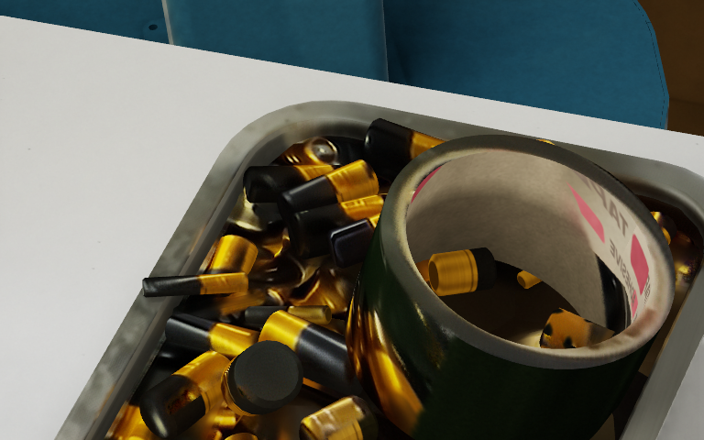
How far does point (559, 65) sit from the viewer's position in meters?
1.487

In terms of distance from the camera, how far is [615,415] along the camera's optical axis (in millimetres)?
645

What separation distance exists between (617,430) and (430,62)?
873 mm

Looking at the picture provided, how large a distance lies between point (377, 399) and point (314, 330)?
0.036 metres

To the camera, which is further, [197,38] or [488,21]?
[488,21]

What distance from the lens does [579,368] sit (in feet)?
1.970

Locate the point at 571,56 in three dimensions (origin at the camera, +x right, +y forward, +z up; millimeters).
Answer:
(159, 1493, 119)

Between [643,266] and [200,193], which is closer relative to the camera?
[643,266]

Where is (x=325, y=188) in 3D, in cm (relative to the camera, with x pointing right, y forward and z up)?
(-0.9, 71.2, 1.1)

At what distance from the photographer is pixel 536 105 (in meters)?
1.460

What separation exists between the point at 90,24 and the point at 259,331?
2.970 feet

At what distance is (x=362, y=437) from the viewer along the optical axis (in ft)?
2.027

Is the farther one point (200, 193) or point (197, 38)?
point (197, 38)

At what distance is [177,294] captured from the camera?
0.687 metres

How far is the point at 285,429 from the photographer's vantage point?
2.084 ft

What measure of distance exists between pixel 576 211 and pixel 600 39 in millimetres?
855

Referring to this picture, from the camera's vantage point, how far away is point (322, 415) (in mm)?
616
